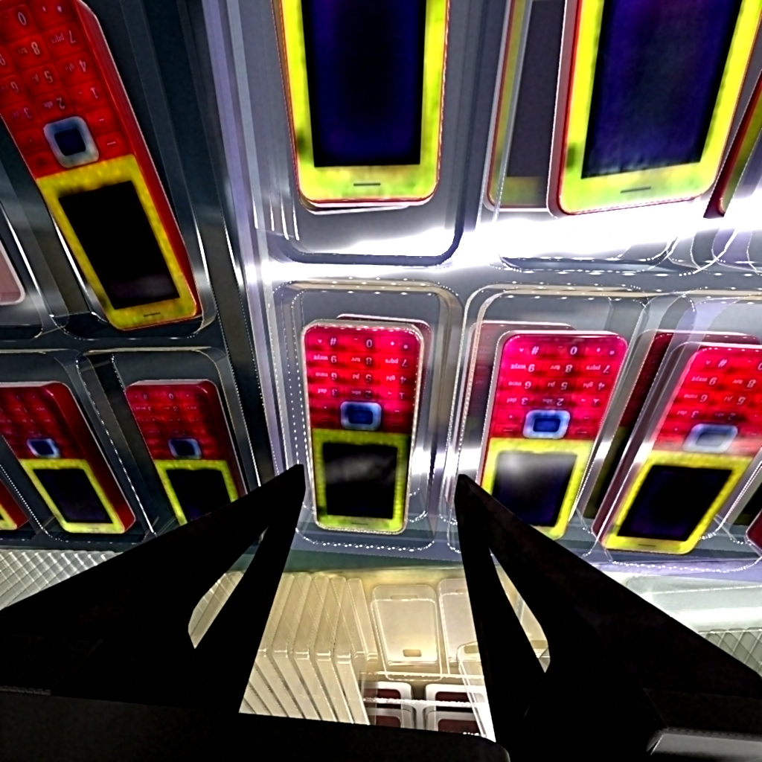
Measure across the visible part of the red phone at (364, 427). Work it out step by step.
Actual size ≈ 5.1 cm
Edges: (310, 426), (412, 429)
Size in the image = √((412 − 310)² + (429 − 426)²) = 102 px
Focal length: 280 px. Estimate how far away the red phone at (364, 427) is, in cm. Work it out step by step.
Distance from the camera = focal length × actual size ÷ size in the image = 280 × 5.1 ÷ 102 = 14.0 cm
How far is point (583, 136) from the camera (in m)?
0.093
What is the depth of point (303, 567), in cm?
23.4
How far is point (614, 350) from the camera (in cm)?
11.8
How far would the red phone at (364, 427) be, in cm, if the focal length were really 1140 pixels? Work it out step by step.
Distance from the camera = focal length × actual size ÷ size in the image = 1140 × 5.1 ÷ 102 = 57.0 cm
